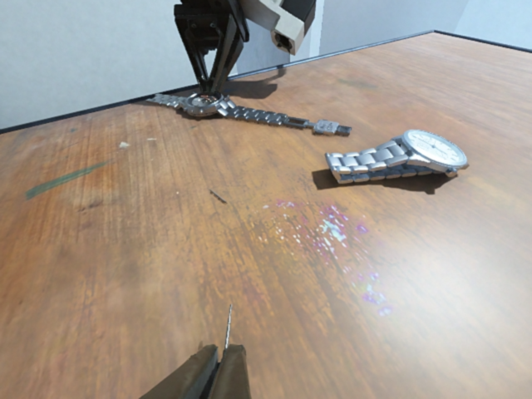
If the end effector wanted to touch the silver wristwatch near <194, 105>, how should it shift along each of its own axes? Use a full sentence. Expressed in the hand's own frame, the displacement to the silver wristwatch near <194, 105> is 2.6 in to the left, 5.6 in up and 7.0 in forward.
